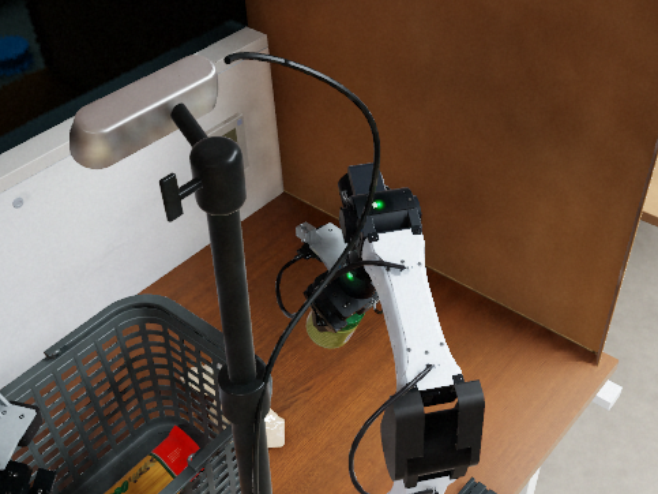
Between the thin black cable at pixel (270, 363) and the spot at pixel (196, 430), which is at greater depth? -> spot at pixel (196, 430)
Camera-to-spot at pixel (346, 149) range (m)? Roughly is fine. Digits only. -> 1.6
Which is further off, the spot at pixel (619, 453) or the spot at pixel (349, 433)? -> spot at pixel (619, 453)
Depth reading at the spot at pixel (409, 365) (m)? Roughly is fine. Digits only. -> 0.8
